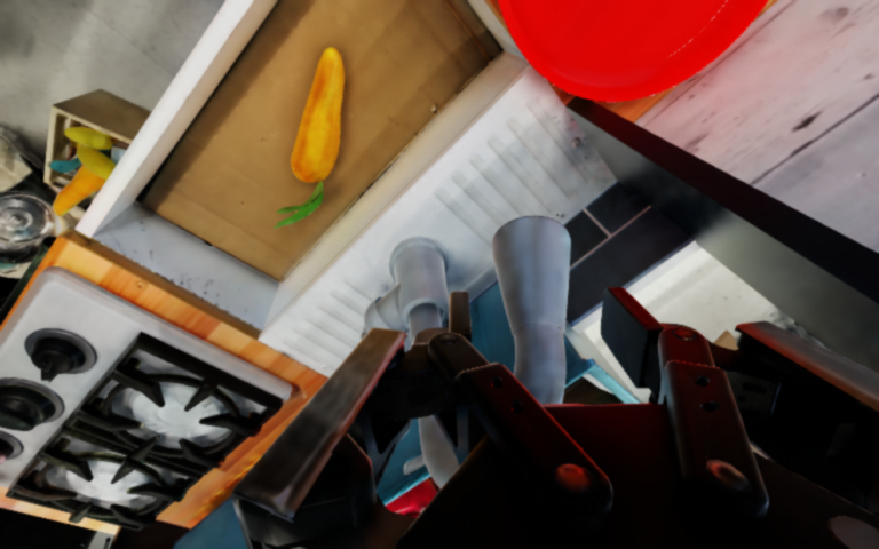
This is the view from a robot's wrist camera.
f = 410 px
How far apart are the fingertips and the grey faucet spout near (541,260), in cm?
2.1cm.
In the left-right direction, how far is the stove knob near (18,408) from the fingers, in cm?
40.2cm left.
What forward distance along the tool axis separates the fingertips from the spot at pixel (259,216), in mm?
234mm.
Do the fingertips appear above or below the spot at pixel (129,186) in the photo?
Below.
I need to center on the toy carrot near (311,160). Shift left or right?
Left.
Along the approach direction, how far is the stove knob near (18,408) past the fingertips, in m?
0.117m.
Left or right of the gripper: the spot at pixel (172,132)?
Left.
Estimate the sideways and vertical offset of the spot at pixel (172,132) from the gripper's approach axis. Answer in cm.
24.6cm left, 6.5cm up.
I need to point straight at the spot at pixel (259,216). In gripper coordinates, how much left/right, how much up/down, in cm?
22.6cm left, 1.5cm down.
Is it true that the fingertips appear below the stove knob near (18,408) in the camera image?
No.
